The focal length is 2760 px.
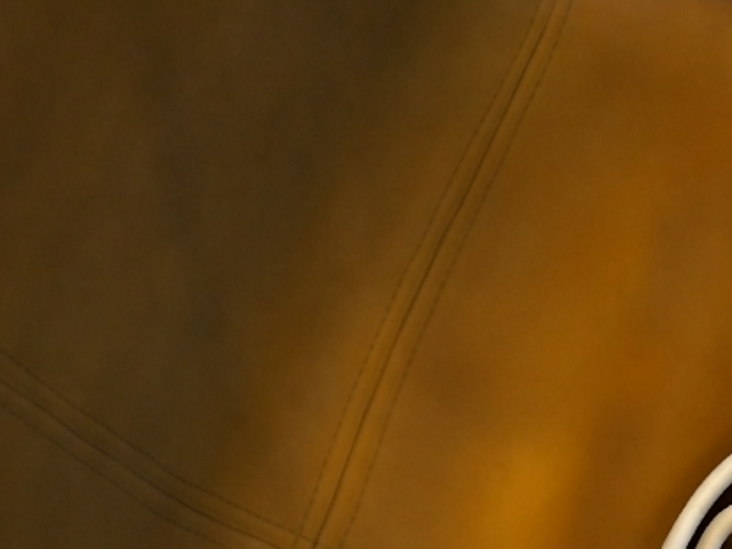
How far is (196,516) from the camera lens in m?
0.78

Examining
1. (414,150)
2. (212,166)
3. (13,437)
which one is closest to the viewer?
(13,437)

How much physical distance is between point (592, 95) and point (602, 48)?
15 millimetres

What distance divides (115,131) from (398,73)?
0.429 ft

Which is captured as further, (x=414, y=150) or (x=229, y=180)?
(x=414, y=150)

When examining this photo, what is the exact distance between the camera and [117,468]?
73.6 cm

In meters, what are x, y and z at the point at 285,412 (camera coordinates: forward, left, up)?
(0.801, 0.023, -0.040)

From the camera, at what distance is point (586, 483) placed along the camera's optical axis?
0.83 meters

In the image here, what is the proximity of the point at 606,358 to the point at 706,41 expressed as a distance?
100mm

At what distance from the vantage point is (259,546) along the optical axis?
2.624ft

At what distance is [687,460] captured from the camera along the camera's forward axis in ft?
2.71

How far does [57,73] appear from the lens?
660 millimetres

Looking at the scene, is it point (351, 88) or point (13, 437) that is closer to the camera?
point (13, 437)

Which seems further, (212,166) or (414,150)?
(414,150)

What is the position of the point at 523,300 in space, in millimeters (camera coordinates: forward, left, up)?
(829, -47, -8)

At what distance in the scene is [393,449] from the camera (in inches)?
32.22

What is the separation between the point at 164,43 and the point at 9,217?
0.07m

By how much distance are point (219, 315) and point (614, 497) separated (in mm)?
142

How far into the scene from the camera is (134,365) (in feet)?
2.39

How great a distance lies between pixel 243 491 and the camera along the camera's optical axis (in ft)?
2.60

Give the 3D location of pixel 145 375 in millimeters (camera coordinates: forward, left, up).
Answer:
(736, 59, -27)

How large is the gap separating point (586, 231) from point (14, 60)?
0.784ft

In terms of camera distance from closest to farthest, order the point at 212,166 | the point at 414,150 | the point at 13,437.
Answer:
the point at 13,437 < the point at 212,166 < the point at 414,150
